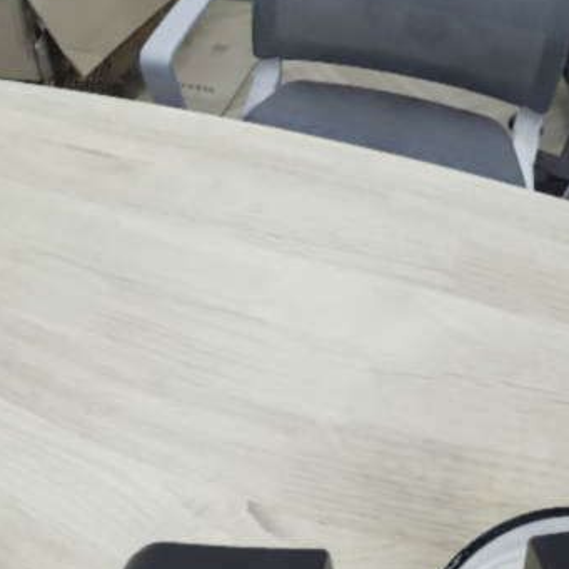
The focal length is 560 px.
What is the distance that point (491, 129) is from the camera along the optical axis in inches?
31.61

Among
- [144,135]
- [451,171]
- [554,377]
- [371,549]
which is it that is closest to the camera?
[371,549]

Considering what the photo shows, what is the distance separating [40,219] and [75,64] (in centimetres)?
106.4

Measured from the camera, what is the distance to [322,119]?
0.820 m

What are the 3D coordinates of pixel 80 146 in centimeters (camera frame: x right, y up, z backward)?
(-16.9, 10.8, -42.5)

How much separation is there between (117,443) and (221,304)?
0.101 metres

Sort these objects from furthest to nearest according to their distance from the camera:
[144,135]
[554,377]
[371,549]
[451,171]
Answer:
1. [144,135]
2. [451,171]
3. [554,377]
4. [371,549]

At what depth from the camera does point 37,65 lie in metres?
1.256

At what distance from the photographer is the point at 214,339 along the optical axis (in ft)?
1.029

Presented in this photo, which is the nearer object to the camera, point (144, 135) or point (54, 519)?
point (54, 519)

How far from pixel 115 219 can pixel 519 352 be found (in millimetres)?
277

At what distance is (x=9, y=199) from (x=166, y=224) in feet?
0.450

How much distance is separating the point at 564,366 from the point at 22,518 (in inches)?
12.30

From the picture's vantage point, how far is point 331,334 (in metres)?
0.313

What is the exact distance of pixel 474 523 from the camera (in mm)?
242

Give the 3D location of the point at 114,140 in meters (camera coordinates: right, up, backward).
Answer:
(-0.141, 0.112, -0.427)

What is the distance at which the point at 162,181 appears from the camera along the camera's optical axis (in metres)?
0.395

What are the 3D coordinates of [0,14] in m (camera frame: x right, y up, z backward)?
(-0.743, 0.639, -1.161)

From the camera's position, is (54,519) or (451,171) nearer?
(54,519)

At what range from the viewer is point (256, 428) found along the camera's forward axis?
0.280 meters

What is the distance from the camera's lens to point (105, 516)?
0.253 metres

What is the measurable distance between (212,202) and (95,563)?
0.239m
